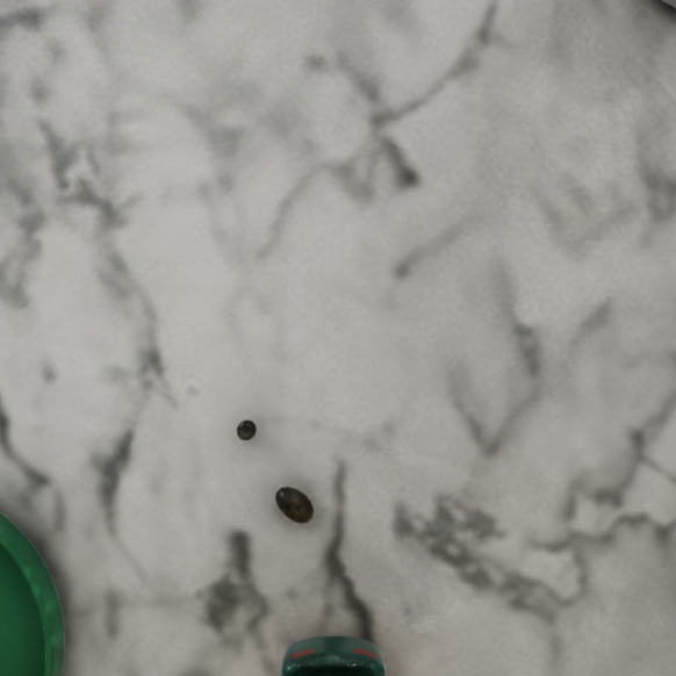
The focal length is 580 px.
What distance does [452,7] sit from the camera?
160mm

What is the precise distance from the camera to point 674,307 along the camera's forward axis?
6.15 inches

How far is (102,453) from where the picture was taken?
0.157 meters

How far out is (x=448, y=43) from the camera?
0.523ft

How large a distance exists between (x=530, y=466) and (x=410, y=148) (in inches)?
3.63

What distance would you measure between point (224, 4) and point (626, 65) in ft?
0.366

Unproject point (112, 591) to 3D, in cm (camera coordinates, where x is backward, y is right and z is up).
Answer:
(-15.6, -6.1, -6.8)

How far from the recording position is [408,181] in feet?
0.519

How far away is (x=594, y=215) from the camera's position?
0.157 metres

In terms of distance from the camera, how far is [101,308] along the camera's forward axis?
0.519 ft

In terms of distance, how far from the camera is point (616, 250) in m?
0.157

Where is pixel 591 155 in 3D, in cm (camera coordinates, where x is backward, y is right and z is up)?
(-15.8, 6.9, 5.0)

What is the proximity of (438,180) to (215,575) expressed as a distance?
123 millimetres

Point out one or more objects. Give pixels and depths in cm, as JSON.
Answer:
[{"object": "coffee bean", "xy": [289, 504], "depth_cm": 15.0}]

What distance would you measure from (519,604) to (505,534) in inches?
0.75
